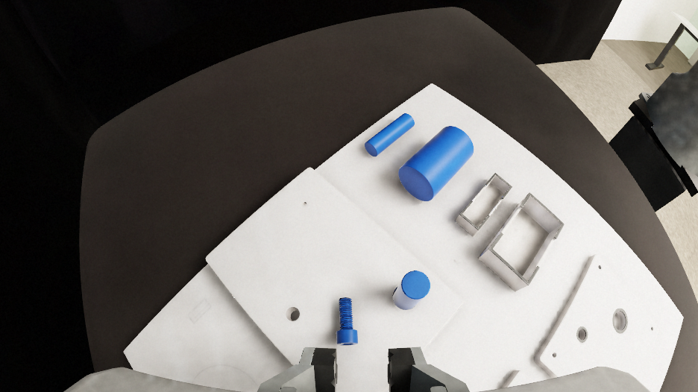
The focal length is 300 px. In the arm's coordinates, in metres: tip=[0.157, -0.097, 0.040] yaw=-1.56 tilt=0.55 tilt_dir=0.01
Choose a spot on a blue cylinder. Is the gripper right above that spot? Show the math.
Blue cylinder: pixel (411, 295)
Where the gripper would land: (361, 358)
Gap right in the picture ≈ 0.025 m
Gap up in the picture ≈ 0.033 m
Picture right, in the arm's axes = (cos(yaw), sin(yaw)) = (cos(-1.56), sin(-1.56)) = (0.011, -1.000)
Picture up, in the arm's axes = (-sin(yaw), cos(yaw)) = (1.000, 0.011)
Move = gap right · picture right + gap up · picture up = 0.025 · (0.011, -1.000) + 0.033 · (1.000, 0.011) = (0.033, -0.025) m
Goal = tip + move = (0.157, -0.097) + (0.033, -0.025) = (0.190, -0.122) m
Length of the move = √(0.033² + (-0.025)²) = 0.041 m
Lined up (within 0.02 m)? 0.041 ≥ 0.02, so no
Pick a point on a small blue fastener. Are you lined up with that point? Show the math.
Small blue fastener: pixel (351, 334)
Where the gripper would land: (361, 358)
Gap right in the picture ≈ -0.006 m
Gap up in the picture ≈ 0.014 m
Picture right, in the arm's axes = (cos(yaw), sin(yaw)) = (cos(-1.56), sin(-1.56)) = (0.011, -1.000)
Picture up, in the arm's axes = (-sin(yaw), cos(yaw)) = (1.000, 0.011)
Move = gap right · picture right + gap up · picture up = -0.006 · (0.011, -1.000) + 0.014 · (1.000, 0.011) = (0.014, 0.006) m
Goal = tip + move = (0.157, -0.097) + (0.014, 0.006) = (0.171, -0.091) m
Length of the move = √(0.014² + 0.006²) = 0.015 m
Lined up (within 0.02 m)? 0.015 < 0.02, so yes
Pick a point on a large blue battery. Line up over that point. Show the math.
Large blue battery: pixel (438, 164)
Where the gripper would land: (361, 358)
Gap right in the picture ≈ 0.054 m
Gap up in the picture ≈ 0.129 m
Picture right, in the arm's axes = (cos(yaw), sin(yaw)) = (cos(-1.56), sin(-1.56)) = (0.011, -1.000)
Picture up, in the arm's axes = (-sin(yaw), cos(yaw)) = (1.000, 0.011)
Move = gap right · picture right + gap up · picture up = 0.054 · (0.011, -1.000) + 0.129 · (1.000, 0.011) = (0.130, -0.053) m
Goal = tip + move = (0.157, -0.097) + (0.130, -0.053) = (0.287, -0.150) m
Length of the move = √(0.130² + (-0.053)²) = 0.140 m
Lined up before the move (within 0.02 m)? 0.140 ≥ 0.02, so no
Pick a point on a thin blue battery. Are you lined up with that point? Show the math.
Thin blue battery: pixel (382, 141)
Where the gripper would land: (361, 358)
Gap right in the picture ≈ 0.017 m
Gap up in the picture ≈ 0.165 m
Picture right, in the arm's axes = (cos(yaw), sin(yaw)) = (cos(-1.56), sin(-1.56)) = (0.011, -1.000)
Picture up, in the arm's axes = (-sin(yaw), cos(yaw)) = (1.000, 0.011)
Move = gap right · picture right + gap up · picture up = 0.017 · (0.011, -1.000) + 0.165 · (1.000, 0.011) = (0.165, -0.015) m
Goal = tip + move = (0.157, -0.097) + (0.165, -0.015) = (0.322, -0.112) m
Length of the move = √(0.165² + (-0.015)²) = 0.166 m
Lined up (within 0.02 m)? 0.166 ≥ 0.02, so no
